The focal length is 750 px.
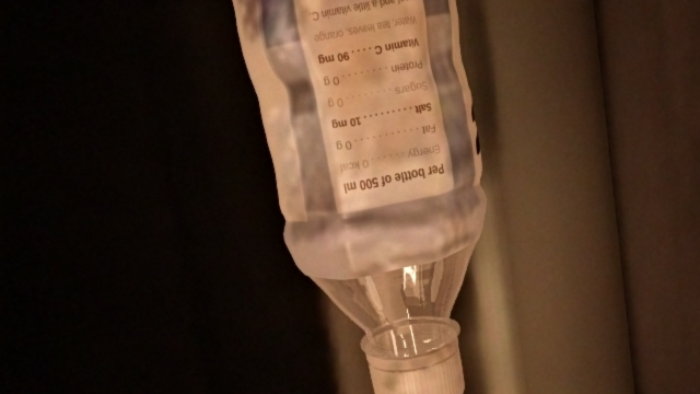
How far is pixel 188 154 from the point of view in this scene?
0.890ft

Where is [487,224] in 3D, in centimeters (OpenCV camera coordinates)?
(4.9, 1.0, 27.0)

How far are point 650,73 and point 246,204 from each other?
141 millimetres

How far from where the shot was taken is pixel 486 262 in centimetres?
27.2

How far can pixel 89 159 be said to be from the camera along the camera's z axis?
10.76 inches

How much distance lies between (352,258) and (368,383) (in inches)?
3.63

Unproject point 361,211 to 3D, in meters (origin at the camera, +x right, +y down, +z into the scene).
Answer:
(0.003, 0.004, 0.206)

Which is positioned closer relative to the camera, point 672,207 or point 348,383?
point 672,207

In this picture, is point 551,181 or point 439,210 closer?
point 439,210

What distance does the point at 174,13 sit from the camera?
26.3 cm

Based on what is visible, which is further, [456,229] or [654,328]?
[654,328]

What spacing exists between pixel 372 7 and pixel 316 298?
0.120 meters

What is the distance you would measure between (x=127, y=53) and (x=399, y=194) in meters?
0.121

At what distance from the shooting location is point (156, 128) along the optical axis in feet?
0.886

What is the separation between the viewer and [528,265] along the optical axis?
272 mm

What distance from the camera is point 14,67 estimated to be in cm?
26.9

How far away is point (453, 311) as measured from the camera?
27.6 cm

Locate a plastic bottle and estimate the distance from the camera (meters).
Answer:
[392, 139], 0.203 meters
